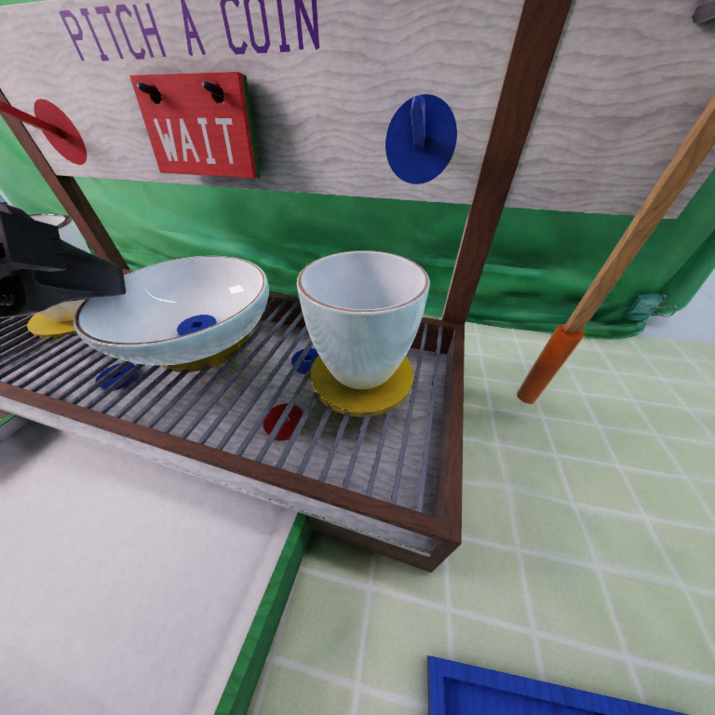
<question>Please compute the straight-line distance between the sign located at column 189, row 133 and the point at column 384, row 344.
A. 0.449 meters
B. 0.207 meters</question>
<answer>B.</answer>
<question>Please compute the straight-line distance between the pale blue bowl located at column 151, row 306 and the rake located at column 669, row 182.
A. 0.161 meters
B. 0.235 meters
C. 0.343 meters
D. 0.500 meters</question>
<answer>C.</answer>
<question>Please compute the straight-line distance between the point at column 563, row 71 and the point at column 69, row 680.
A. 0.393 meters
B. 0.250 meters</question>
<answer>A.</answer>
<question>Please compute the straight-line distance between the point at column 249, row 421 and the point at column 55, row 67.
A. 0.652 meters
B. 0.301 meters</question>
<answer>B.</answer>
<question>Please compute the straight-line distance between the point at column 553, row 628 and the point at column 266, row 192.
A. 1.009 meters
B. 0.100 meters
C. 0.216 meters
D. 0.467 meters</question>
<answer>D.</answer>
